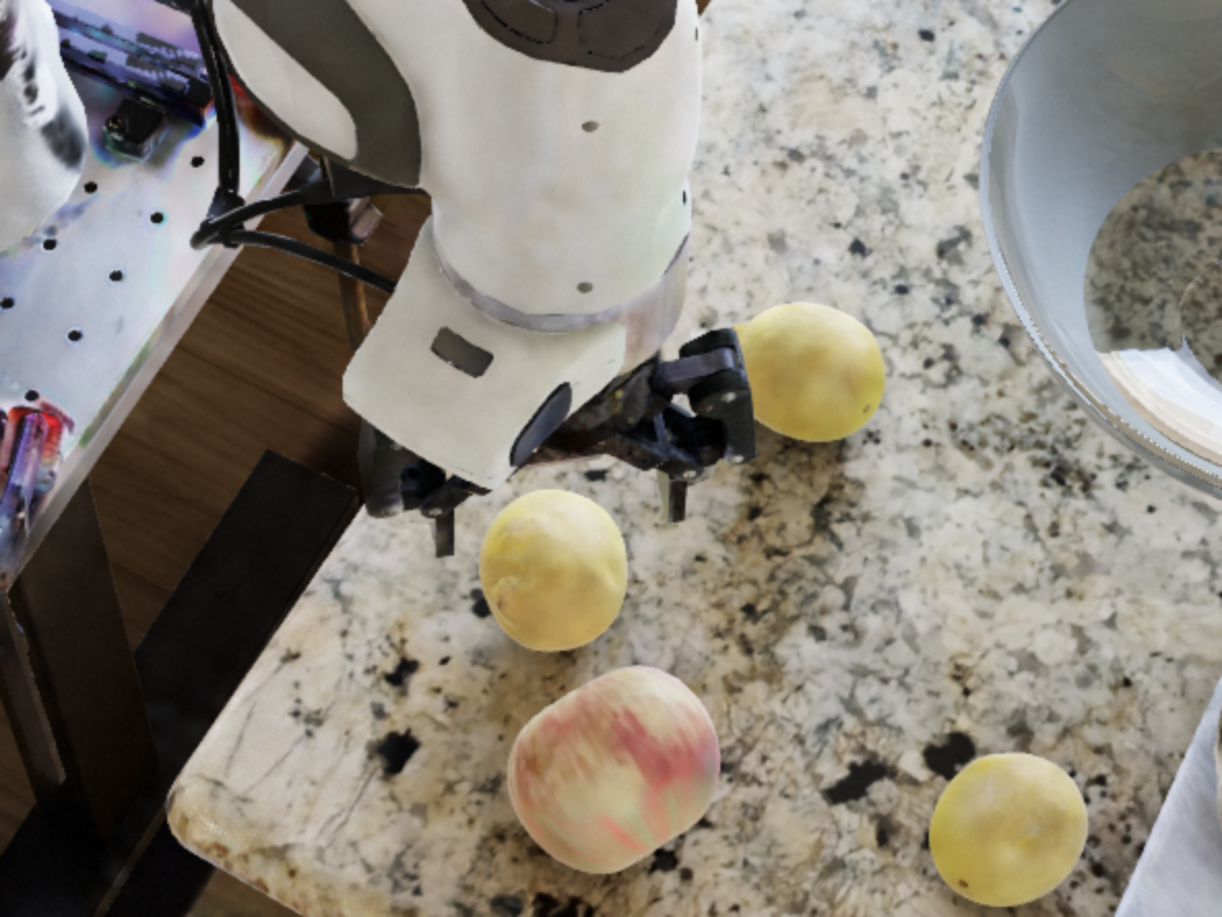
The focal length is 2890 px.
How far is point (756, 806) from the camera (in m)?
1.176
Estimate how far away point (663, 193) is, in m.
0.909
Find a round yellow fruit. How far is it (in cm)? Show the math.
Location: (1024, 831)
Edge pixels: (928, 830), (1087, 830)
Size in pixels = 1087 - 928 = 159 px
Physical size ≈ 6.2 cm
Distance = focal length · physical size / size in pixels = 2890 · 6.2 / 159 = 112.7 cm
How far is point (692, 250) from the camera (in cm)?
130.6
